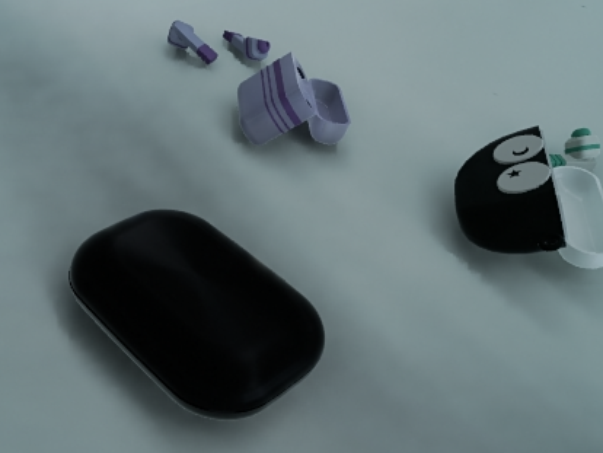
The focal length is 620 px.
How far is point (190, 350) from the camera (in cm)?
18.4
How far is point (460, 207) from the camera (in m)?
0.266
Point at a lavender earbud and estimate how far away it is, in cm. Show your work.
Pixel: (176, 38)
Edge pixels: (170, 29), (218, 56)
Apparent span = sqrt((218 - 170)^2 + (56 - 29)^2) = 55 px
Actual span ≈ 3.2 cm
Distance from the camera = focal length * actual span / apparent span = 620 * 3.2 / 55 = 36.1 cm
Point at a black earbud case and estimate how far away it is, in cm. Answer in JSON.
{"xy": [506, 181], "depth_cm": 25.5}
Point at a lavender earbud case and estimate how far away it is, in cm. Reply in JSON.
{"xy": [290, 102], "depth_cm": 29.6}
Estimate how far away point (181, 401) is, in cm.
18.4
